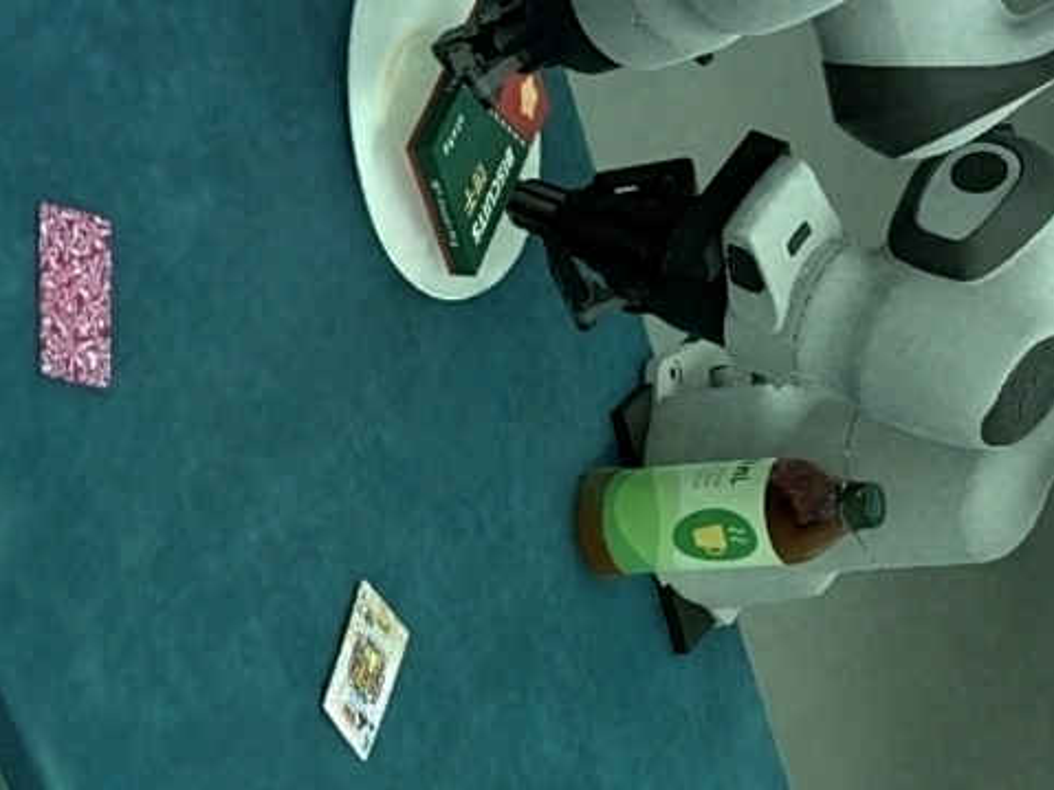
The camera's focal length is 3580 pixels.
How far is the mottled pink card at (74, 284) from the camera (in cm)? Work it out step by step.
Actual span ≈ 8.6 cm
Opposite edges: (74, 209), (74, 382)
Apparent span = 382 − 209 = 173 px
Depth = focal length × actual span / apparent span = 3580 × 8.6 / 173 = 178.0 cm
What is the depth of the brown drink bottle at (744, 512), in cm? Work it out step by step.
Actual span ≈ 17.3 cm
Opposite edges: (574, 525), (844, 506)
Apparent span = √((844 − 574)² + (525 − 506)²) = 271 px
Depth = focal length × actual span / apparent span = 3580 × 17.3 / 271 = 228.5 cm
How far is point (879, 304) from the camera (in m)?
1.950
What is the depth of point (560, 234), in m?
2.057
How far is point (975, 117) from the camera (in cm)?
183.0
